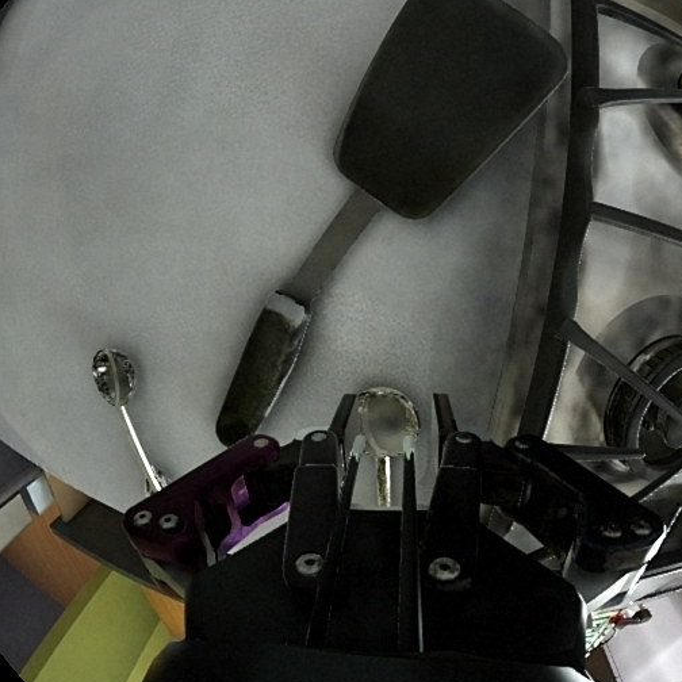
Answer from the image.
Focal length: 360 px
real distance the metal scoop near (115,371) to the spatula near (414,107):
27 cm
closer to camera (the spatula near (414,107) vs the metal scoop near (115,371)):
the spatula
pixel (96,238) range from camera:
23 cm
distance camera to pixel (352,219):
19 cm
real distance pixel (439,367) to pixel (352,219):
10 cm
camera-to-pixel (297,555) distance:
6 cm
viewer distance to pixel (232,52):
17 cm
